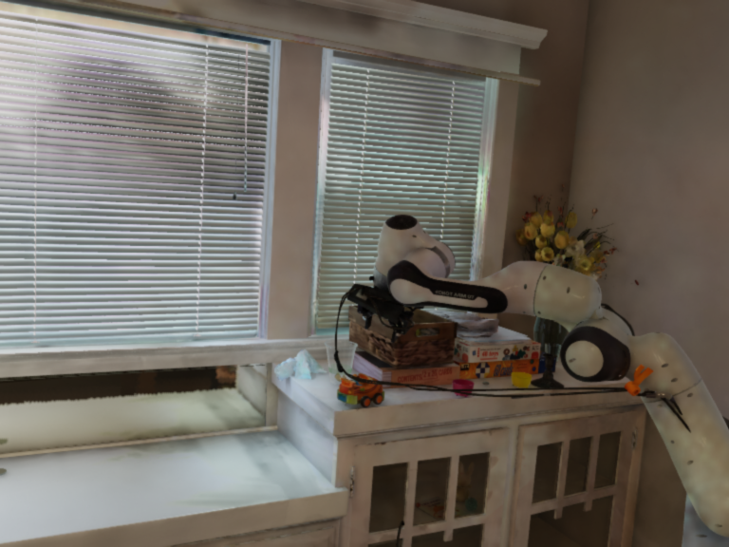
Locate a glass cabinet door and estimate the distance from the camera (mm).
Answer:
(575, 499), 2051 mm

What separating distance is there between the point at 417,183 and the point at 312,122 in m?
0.415

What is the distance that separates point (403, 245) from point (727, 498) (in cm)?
75.6

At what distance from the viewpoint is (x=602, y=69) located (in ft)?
7.634

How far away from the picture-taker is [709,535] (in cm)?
122.3

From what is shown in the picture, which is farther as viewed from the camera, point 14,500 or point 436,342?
point 436,342

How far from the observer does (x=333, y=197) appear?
203.3 centimetres

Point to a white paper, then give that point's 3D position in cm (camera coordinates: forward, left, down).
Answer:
(512,336), at (205.0, -45.2, 19.3)

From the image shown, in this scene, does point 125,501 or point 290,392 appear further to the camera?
point 290,392

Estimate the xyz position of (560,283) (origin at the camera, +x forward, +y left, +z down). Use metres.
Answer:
(1.287, -0.376, 0.019)

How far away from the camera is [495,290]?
1.319 m

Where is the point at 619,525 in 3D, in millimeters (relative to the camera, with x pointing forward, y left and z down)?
(2176, -825, 816)

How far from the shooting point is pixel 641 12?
218.5 centimetres

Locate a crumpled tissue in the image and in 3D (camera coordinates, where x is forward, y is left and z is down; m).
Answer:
(309, 366), at (1.923, 0.158, 0.267)

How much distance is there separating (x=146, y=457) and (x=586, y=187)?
1.703 meters

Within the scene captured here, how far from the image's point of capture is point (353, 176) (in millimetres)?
2061

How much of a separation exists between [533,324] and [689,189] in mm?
718

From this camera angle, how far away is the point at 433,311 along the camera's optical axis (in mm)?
2175

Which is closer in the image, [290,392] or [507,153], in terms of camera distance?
[290,392]

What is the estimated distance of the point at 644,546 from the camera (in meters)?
2.173
